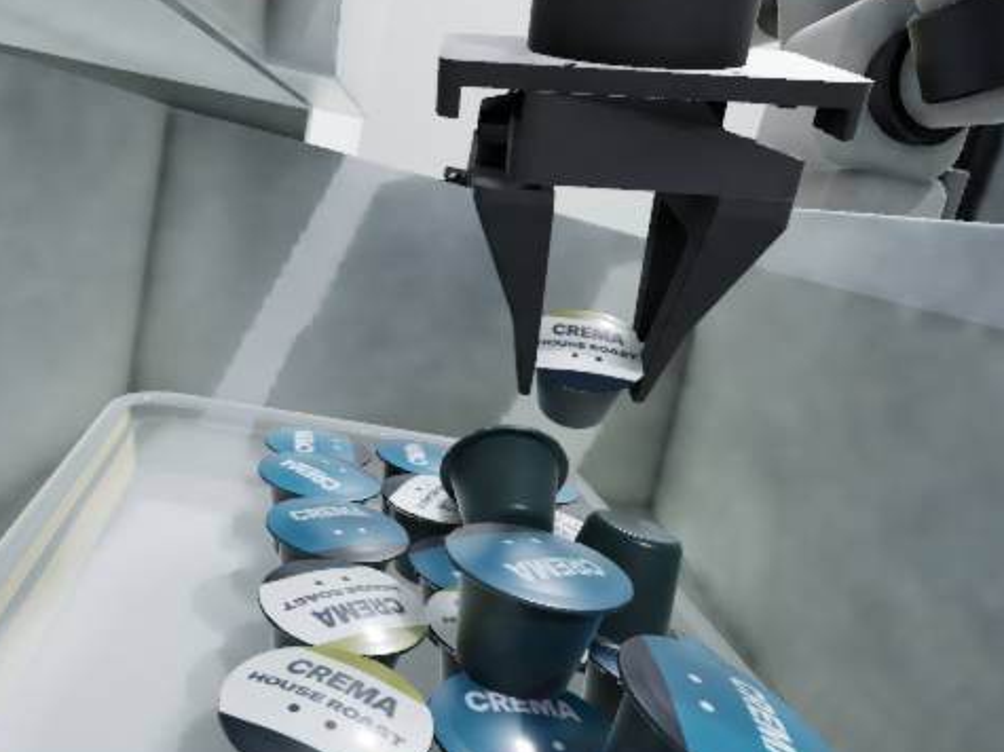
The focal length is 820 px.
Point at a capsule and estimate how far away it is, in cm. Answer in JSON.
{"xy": [571, 341], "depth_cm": 25.8}
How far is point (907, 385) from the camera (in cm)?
21.4
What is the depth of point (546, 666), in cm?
15.9
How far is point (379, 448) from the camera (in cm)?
29.9
